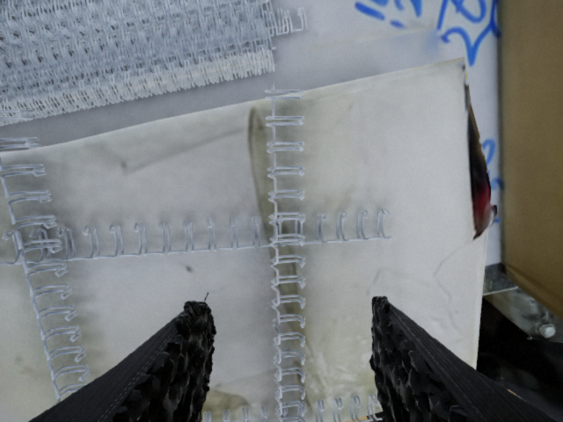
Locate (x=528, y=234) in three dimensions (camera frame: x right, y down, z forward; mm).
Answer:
(162, 15, 239)

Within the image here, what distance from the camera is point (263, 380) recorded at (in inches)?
6.39

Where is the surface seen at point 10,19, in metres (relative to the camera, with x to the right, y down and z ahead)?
(-0.141, -0.100, 0.190)

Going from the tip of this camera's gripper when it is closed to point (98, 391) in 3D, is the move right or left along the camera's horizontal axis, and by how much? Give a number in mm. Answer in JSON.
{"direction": "left", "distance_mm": 31}

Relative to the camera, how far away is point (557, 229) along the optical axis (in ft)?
0.70

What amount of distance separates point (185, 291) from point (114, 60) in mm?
141

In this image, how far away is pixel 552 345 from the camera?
4.001 feet

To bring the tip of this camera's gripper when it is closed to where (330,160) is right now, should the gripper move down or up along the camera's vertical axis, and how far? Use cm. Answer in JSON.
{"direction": "up", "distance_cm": 4.9}

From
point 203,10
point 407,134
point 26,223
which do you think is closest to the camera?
point 26,223

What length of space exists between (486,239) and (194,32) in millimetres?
184

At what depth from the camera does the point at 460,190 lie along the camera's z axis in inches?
5.99

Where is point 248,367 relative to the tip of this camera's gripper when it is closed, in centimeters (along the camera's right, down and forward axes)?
(-1.7, 3.9, 6.0)

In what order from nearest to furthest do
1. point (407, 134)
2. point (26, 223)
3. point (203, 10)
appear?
point (26, 223) < point (407, 134) < point (203, 10)

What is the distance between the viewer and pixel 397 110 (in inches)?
5.50

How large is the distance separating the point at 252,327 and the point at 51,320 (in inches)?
3.08

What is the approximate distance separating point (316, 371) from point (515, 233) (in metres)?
0.18

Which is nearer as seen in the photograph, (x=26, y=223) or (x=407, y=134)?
(x=26, y=223)

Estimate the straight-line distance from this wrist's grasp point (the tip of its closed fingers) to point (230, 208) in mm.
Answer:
55

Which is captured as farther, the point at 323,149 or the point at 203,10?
the point at 203,10

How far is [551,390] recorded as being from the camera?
108.8 centimetres

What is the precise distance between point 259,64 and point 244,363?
16.0cm

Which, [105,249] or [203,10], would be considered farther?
[203,10]

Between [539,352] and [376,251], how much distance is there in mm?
1455

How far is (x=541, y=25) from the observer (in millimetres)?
189

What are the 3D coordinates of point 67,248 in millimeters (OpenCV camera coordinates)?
(-79, 14, 133)

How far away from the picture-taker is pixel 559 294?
0.735 ft

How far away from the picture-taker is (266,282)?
5.91 inches
